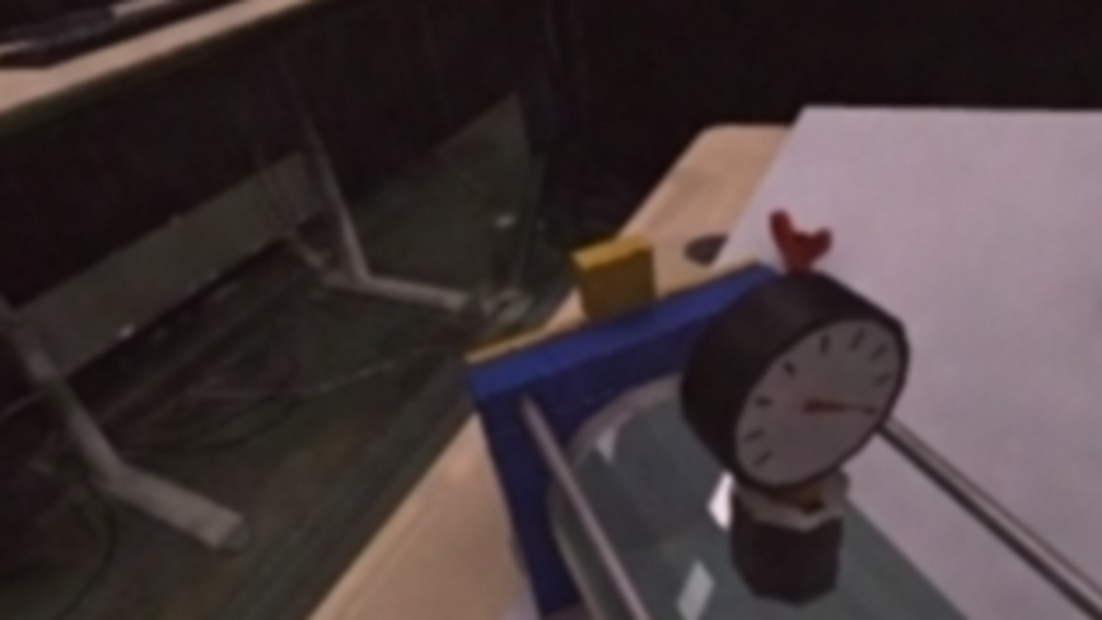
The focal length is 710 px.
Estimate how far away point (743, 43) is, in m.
1.625
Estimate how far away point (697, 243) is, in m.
0.578
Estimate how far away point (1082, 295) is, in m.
0.414
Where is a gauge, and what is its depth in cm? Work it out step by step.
Position in the image: (802, 404)
Edges: (720, 465), (862, 294)
Size in pixels = √((862 - 720)² + (465 - 294)²) = 222 px
Actual size ≈ 4.2 cm
Depth = focal length × actual size / size in pixels = 710 × 4.2 / 222 = 13.4 cm
